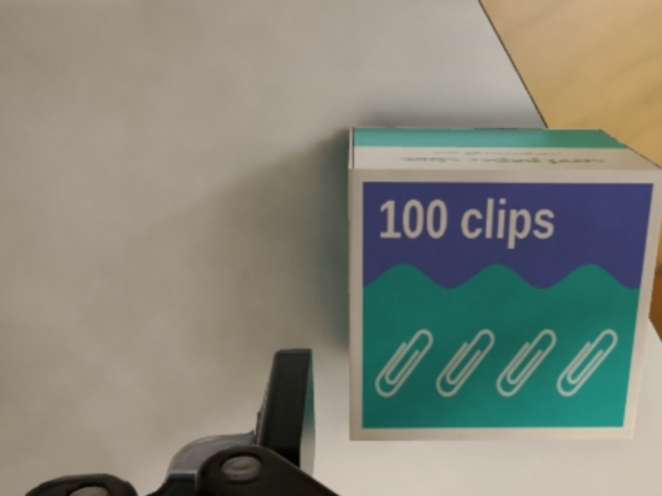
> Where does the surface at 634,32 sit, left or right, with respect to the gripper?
The answer is right.
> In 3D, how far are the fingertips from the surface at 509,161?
Distance is 56 millimetres.
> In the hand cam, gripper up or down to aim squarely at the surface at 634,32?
Move up in the image.
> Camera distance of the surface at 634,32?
Roughly 393 millimetres.
